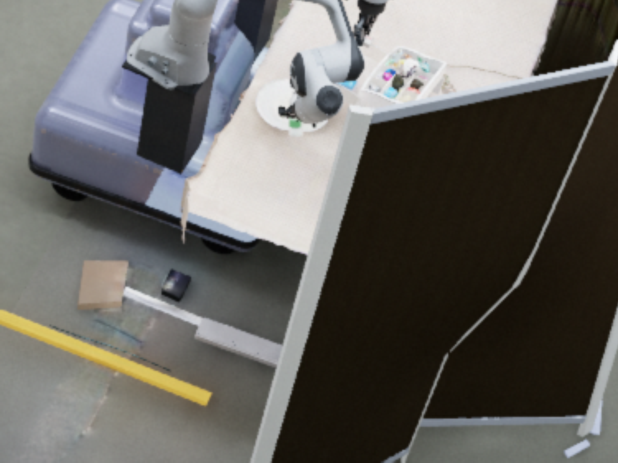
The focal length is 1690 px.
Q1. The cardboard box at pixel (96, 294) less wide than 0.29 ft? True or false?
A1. false

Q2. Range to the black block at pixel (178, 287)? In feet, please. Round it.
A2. 16 ft

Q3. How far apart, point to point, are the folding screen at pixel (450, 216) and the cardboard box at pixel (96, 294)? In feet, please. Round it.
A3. 5 ft

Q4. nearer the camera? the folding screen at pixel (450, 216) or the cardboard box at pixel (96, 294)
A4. the folding screen

